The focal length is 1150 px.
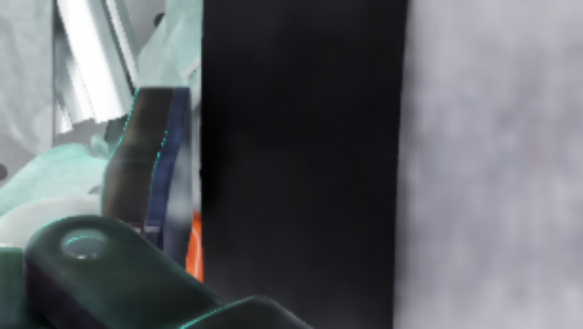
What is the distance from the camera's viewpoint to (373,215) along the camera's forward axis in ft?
0.47

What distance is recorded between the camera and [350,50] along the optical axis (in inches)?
5.46

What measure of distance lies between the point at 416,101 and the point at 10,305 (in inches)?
2.11

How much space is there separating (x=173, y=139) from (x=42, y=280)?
0.04 metres

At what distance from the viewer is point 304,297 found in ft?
0.49

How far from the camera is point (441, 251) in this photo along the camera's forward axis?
14.1 centimetres

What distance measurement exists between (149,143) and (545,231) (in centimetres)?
4.8

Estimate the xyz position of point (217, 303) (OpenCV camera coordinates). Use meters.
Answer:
(-0.007, 0.013, 0.104)

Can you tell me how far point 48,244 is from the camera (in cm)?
11.2

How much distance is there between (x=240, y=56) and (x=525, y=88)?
38mm

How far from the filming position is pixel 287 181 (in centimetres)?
14.7

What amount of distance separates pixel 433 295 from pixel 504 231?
0.043 feet

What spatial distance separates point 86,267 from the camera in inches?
4.26

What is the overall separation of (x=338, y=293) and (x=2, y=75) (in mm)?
193

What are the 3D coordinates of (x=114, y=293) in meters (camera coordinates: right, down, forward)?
(-0.016, 0.012, 0.104)

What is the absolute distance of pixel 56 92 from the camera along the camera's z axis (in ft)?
1.06

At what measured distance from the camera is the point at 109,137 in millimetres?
334

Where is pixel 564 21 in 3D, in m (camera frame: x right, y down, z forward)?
(0.030, -0.016, 0.127)
